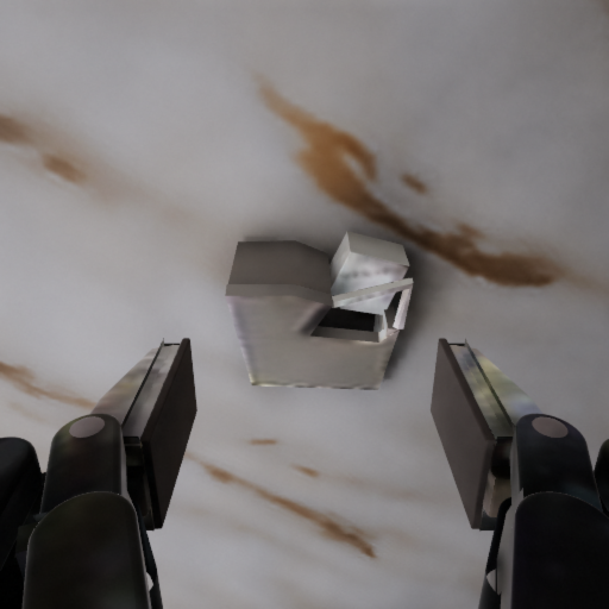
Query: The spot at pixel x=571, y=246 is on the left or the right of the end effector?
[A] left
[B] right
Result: [B]
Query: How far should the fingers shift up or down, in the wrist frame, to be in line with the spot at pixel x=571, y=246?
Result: 0.4 inches up
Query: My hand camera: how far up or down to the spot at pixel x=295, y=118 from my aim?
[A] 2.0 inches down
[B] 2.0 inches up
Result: [B]
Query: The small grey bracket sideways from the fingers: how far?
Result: 0.3 inches to the left
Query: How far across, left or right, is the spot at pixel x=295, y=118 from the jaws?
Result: 0.2 inches to the left
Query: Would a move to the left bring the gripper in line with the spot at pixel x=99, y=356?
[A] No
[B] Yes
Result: [B]
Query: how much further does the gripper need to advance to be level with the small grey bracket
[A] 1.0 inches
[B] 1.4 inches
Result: [B]
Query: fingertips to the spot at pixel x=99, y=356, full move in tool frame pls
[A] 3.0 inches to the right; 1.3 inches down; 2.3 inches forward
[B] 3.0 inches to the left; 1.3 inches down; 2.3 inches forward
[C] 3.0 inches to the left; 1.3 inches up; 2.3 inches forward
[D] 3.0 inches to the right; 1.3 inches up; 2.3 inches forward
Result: [B]
